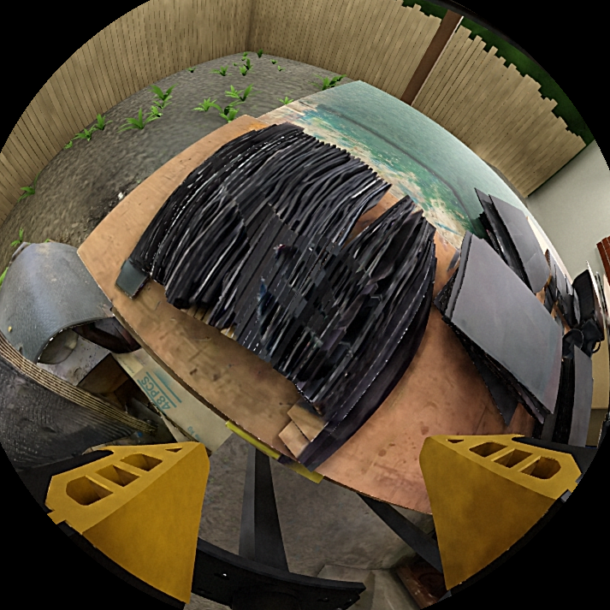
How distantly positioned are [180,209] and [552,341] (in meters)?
0.468

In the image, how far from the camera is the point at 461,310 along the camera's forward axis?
0.581 ft

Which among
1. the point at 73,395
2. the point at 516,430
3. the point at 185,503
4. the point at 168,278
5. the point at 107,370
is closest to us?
the point at 185,503

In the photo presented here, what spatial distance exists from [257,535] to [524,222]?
656 millimetres

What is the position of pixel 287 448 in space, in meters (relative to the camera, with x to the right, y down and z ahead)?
(-0.013, 0.113, 0.157)

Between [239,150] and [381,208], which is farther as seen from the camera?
[381,208]

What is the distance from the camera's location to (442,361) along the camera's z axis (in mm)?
208

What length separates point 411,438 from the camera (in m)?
0.180

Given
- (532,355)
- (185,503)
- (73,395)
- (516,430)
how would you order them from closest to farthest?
(185,503), (532,355), (516,430), (73,395)

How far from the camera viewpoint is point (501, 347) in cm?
17.0

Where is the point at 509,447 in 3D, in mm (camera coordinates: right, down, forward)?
(61, 43, 40)

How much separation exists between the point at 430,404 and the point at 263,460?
0.446 meters

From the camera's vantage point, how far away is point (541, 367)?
16.8cm

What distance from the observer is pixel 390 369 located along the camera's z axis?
7.24 inches

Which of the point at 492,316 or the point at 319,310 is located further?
the point at 492,316

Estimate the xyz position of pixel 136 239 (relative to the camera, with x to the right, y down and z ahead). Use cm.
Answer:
(-16.9, -6.5, 18.0)

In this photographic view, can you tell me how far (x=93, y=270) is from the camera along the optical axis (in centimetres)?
16.2

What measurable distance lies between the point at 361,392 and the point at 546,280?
432 millimetres

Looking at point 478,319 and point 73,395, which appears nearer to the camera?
point 478,319

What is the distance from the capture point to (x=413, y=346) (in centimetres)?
19.8

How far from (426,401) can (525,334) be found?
150 mm

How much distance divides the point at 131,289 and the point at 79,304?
633 millimetres

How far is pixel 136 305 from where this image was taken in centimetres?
16.5
